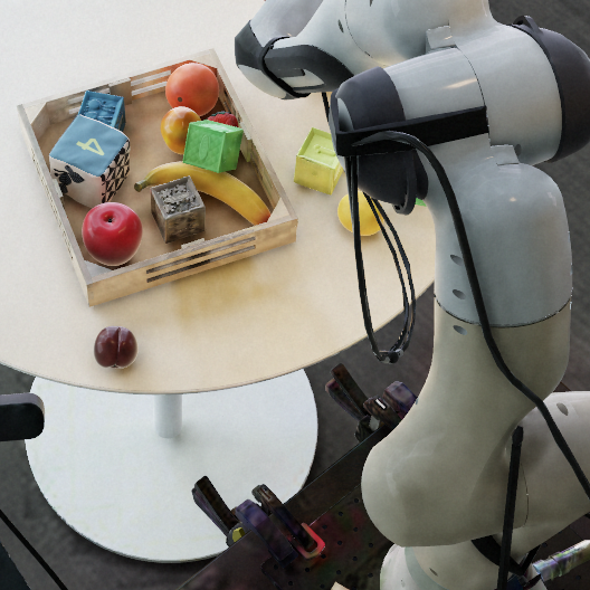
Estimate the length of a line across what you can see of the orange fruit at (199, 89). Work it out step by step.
True size ≈ 7.1 cm
Opposite edges: (167, 80), (218, 95)
Size in pixels = √((218 − 167)² + (95 − 80)²) = 53 px
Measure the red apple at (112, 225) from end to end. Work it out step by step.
True size ≈ 7.9 cm
Opposite edges: (112, 202), (112, 265)
Size in pixels = 265 − 202 = 63 px
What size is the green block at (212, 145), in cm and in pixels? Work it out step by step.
True size ≈ 7.3 cm
Opposite edges: (186, 141), (239, 151)
Size in pixels = √((239 − 186)² + (151 − 141)²) = 54 px
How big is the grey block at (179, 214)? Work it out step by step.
True size ≈ 7.5 cm
Opposite edges: (169, 182), (187, 236)
Size in pixels = √((187 − 169)² + (236 − 182)²) = 57 px
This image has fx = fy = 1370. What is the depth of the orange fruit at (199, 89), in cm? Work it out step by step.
Depth = focal length × true size ÷ size in pixels = 1370 × 7.1 ÷ 53 = 183.5 cm
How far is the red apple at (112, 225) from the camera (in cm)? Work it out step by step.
Depth = focal length × true size ÷ size in pixels = 1370 × 7.9 ÷ 63 = 171.8 cm
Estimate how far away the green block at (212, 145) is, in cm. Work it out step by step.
Depth = focal length × true size ÷ size in pixels = 1370 × 7.3 ÷ 54 = 185.2 cm
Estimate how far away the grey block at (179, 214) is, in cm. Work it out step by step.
Depth = focal length × true size ÷ size in pixels = 1370 × 7.5 ÷ 57 = 180.3 cm
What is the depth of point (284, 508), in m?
1.59
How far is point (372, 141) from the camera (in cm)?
105.9
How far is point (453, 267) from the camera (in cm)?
109.2
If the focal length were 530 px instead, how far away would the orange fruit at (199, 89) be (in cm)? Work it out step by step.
Depth = focal length × true size ÷ size in pixels = 530 × 7.1 ÷ 53 = 71.0 cm
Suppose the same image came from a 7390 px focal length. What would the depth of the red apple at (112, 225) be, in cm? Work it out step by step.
Depth = focal length × true size ÷ size in pixels = 7390 × 7.9 ÷ 63 = 926.7 cm
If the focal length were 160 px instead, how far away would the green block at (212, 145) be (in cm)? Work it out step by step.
Depth = focal length × true size ÷ size in pixels = 160 × 7.3 ÷ 54 = 21.6 cm
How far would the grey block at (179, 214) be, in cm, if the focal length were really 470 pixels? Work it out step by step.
Depth = focal length × true size ÷ size in pixels = 470 × 7.5 ÷ 57 = 61.8 cm
